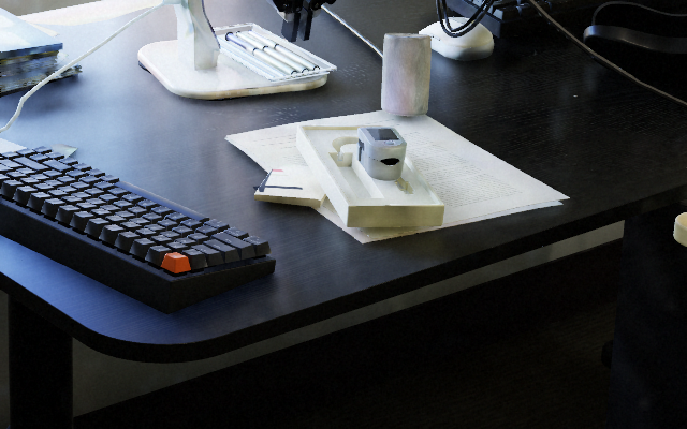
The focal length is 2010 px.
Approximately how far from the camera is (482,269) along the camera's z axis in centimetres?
320.4

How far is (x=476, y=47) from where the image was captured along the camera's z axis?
2.260 m

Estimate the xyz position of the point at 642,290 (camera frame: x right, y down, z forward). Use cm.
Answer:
(40.6, 10.3, 272.9)

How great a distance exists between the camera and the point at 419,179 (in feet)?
6.146

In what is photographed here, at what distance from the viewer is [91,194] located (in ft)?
5.821

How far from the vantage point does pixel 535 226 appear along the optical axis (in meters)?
1.838

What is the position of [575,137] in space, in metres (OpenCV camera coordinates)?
(0.238, -0.079, 2.056)

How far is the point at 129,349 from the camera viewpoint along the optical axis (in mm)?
1591

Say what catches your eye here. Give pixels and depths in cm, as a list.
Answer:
- small keyboard (147, 265): 165.2 cm
- white box (320, 153): 191.3 cm
- white desk lamp (198, 72): 215.5 cm

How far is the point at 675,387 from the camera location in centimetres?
273.0

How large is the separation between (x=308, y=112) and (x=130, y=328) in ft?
1.762

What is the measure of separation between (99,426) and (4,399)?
0.165 meters

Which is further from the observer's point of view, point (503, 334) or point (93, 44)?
point (503, 334)

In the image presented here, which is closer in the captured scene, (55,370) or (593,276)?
(55,370)

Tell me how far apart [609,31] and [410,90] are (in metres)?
0.273

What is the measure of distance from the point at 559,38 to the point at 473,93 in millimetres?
238

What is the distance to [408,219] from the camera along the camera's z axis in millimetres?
1810

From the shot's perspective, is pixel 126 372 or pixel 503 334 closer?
pixel 126 372
